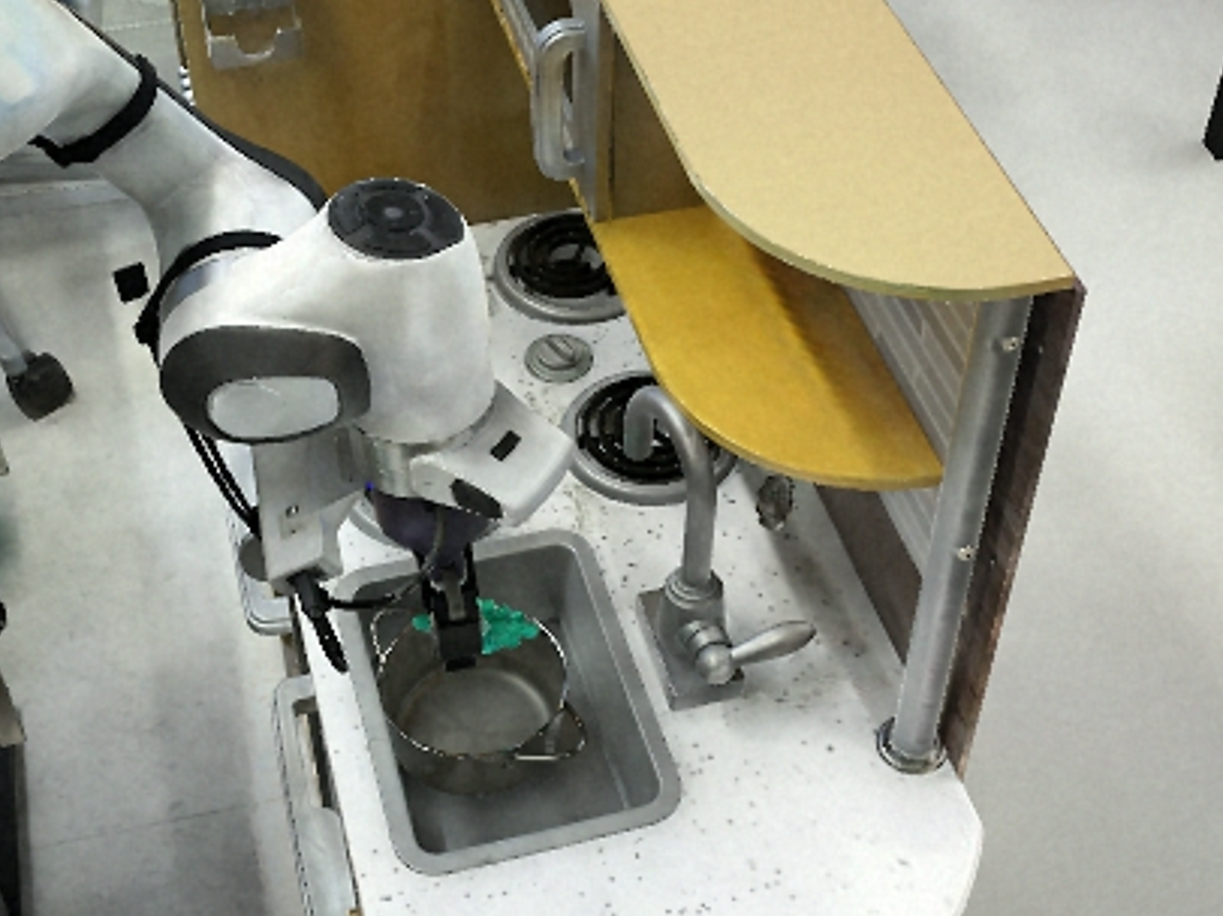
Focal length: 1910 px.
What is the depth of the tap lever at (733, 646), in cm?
122.7
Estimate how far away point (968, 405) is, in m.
1.008
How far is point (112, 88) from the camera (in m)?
0.986
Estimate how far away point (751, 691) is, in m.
1.266
